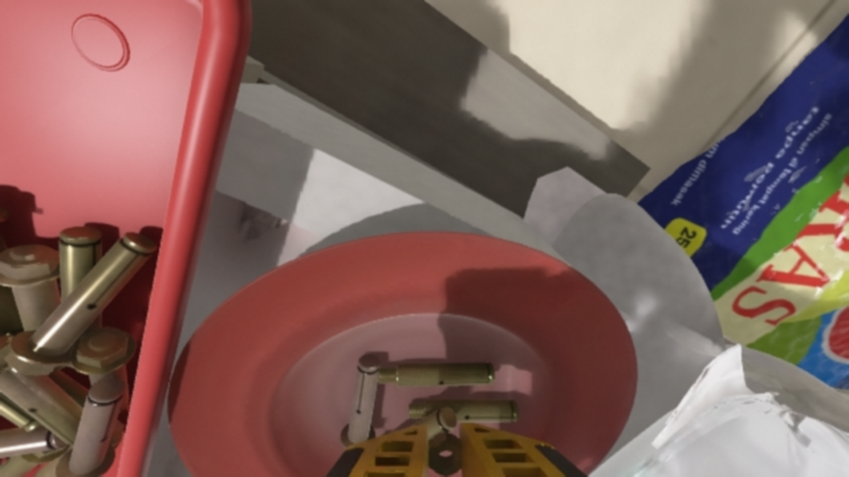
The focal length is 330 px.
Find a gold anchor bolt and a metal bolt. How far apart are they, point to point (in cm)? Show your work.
Gold anchor bolt: at (460, 376), depth ≈ 16.9 cm
Metal bolt: at (362, 384), depth ≈ 16.3 cm
Gap in the image plane ≈ 4.9 cm
Depth gap = 16.9 − 16.3 = 0.6 cm
Distance = √(gap in the image plane² + depth gap²) = √(4.9² + 0.6²) = 4.9 cm
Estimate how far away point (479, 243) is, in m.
0.12
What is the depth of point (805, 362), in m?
0.48
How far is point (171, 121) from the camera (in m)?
0.12
